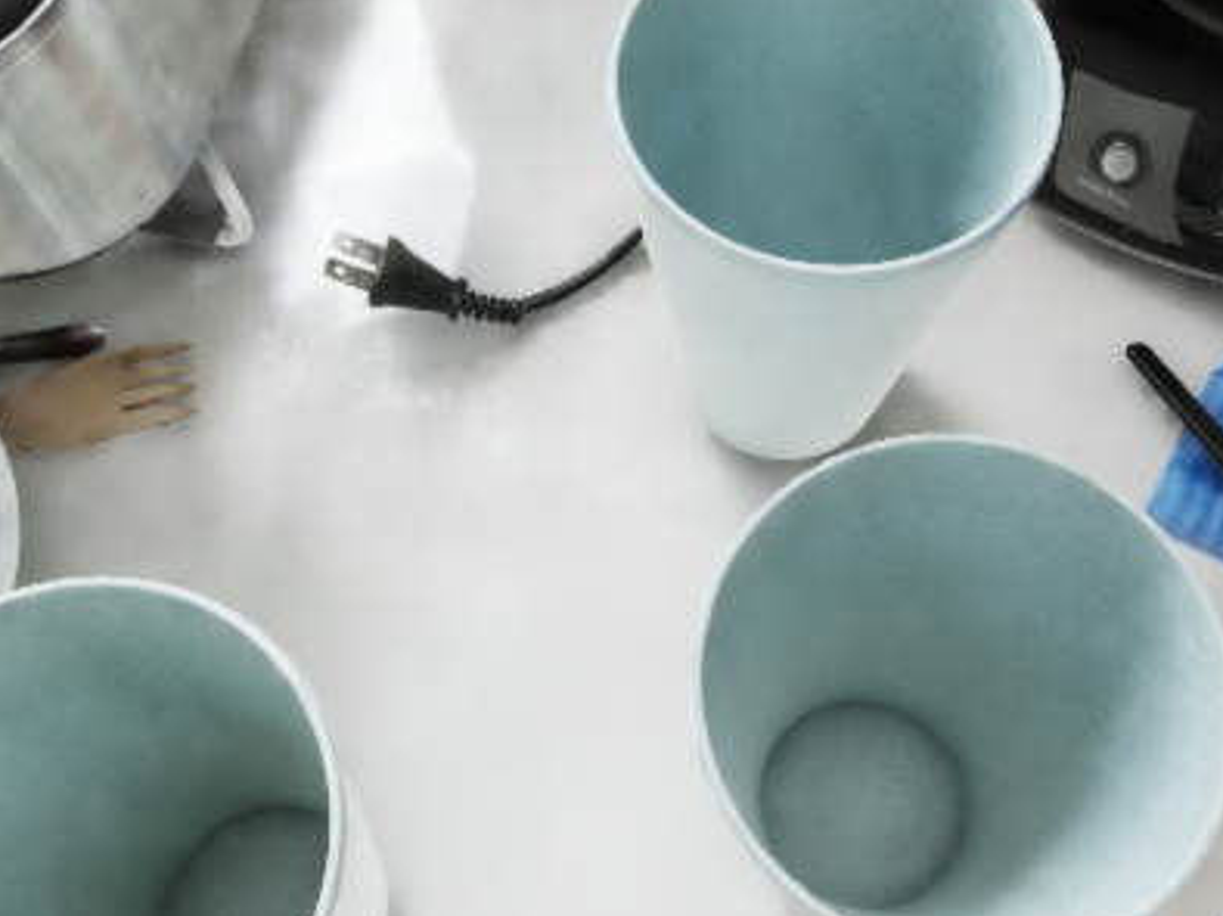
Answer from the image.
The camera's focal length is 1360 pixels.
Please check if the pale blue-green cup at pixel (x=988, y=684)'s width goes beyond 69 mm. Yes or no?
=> yes
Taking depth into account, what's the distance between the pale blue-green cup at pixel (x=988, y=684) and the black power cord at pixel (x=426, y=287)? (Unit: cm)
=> I'd say 18.2 cm.
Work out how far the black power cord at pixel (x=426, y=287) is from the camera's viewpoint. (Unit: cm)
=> About 37.5 cm.
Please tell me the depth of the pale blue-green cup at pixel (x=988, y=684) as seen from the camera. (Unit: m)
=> 0.308 m from the camera.
